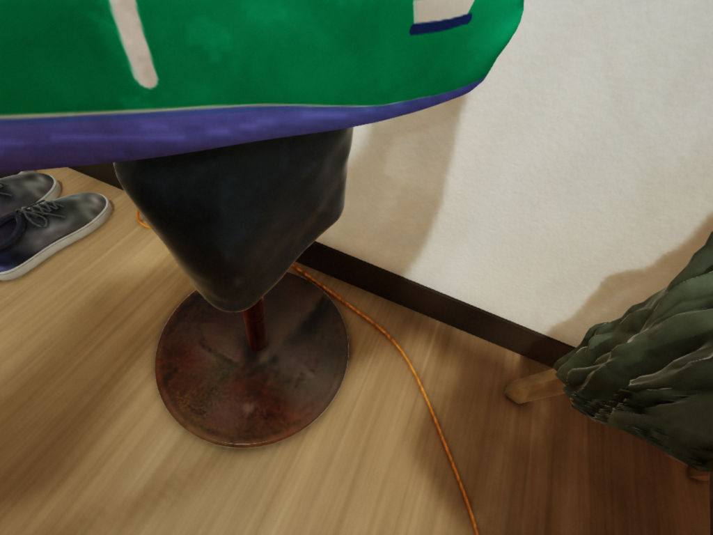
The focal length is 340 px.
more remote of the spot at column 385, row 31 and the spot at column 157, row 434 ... spot at column 157, row 434
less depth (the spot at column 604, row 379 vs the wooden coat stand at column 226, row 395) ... spot at column 604, row 379
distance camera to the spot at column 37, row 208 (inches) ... 28.0
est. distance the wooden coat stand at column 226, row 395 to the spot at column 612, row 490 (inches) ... 31.7
